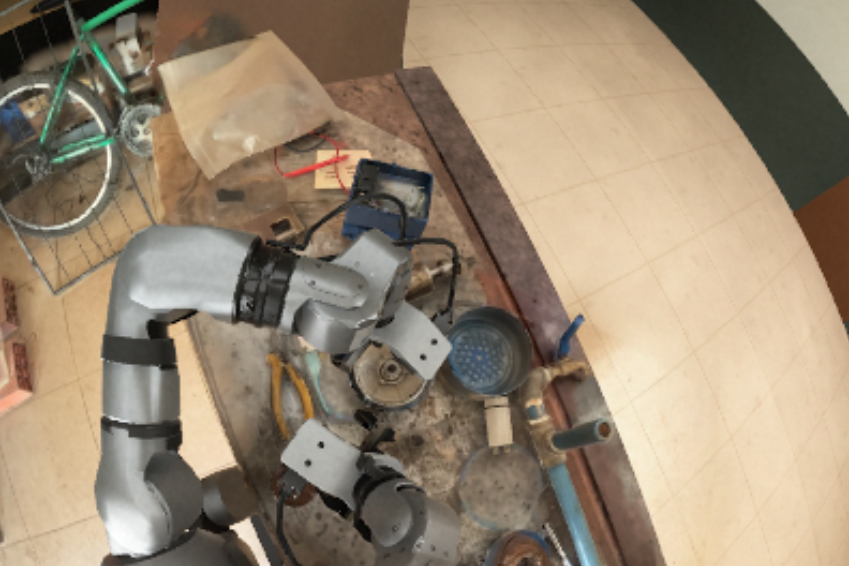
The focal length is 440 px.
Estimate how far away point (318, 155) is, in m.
0.668
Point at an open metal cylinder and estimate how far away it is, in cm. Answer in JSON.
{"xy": [502, 356], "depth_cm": 62.4}
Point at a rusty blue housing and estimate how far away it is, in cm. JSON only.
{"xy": [526, 560], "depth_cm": 51.3}
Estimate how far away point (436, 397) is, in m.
0.583
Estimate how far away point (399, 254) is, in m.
0.337
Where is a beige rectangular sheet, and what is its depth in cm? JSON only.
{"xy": [228, 103], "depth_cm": 60.0}
